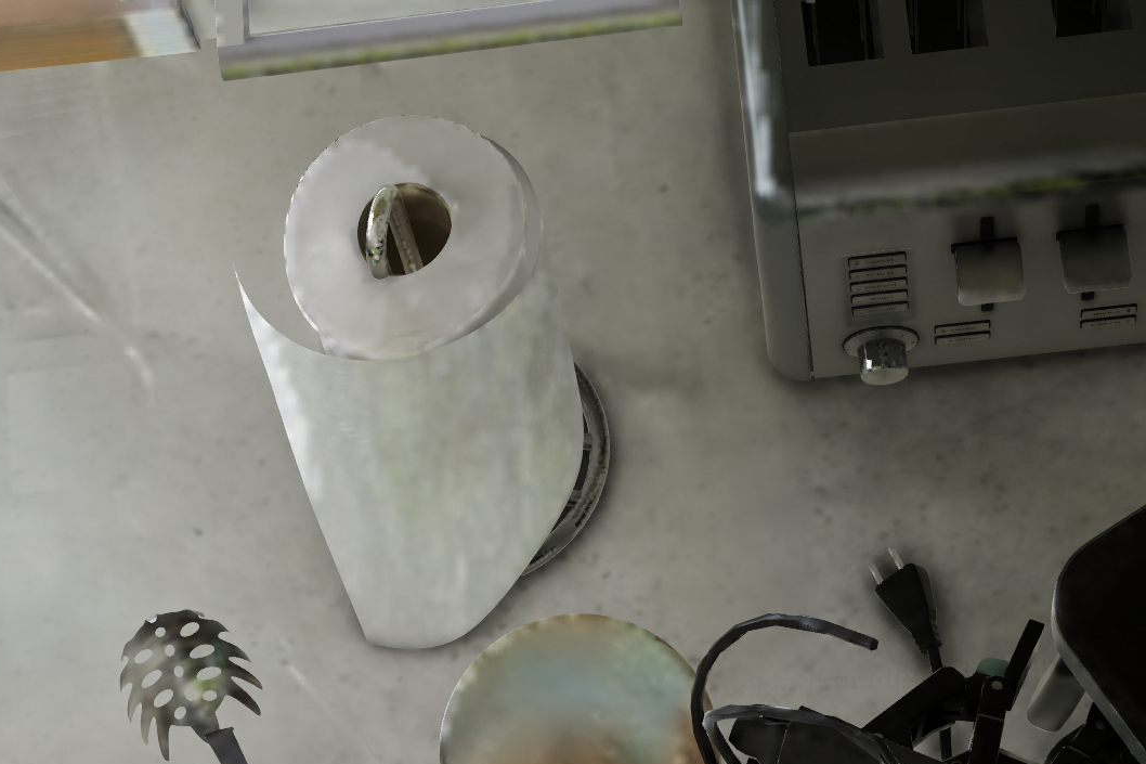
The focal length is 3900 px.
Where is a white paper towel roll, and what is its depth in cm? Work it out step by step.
Pixel: (467, 387)
Edge pixels: (283, 424), (566, 330)
Size in pixels = √((566 - 283)² + (424 - 330)²) = 298 px
True size ≈ 13.6 cm
Distance from the camera = focal length × true size / size in pixels = 3900 × 13.6 / 298 = 178.0 cm
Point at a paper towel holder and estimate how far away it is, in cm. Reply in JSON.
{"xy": [593, 415], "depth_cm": 193.0}
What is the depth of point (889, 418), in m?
1.921
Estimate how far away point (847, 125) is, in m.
1.759
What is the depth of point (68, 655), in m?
1.933
